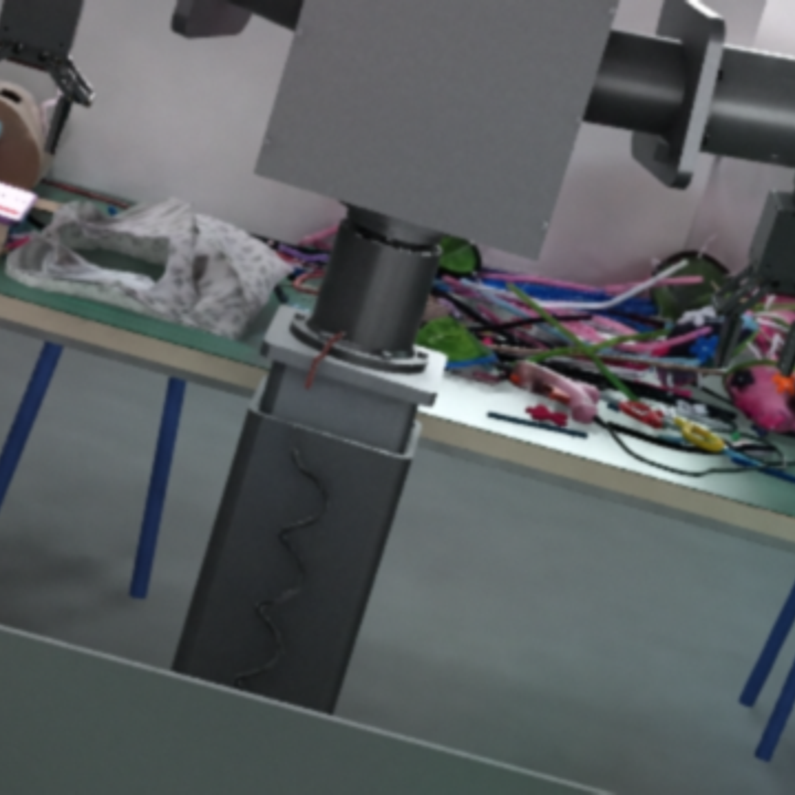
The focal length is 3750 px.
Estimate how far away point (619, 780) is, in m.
5.28
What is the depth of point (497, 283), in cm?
439.6
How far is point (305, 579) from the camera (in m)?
3.48
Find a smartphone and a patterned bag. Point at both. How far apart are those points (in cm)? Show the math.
Smartphone: pixel (12, 202), depth ≈ 414.1 cm
Patterned bag: pixel (204, 292), depth ≈ 399.4 cm
Gap in the image plane ≈ 24.7 cm
Depth gap = 414.1 - 399.4 = 14.7 cm
Distance = sqrt(gap in the image plane^2 + depth gap^2) = sqrt(24.7^2 + 14.7^2) = 28.7 cm
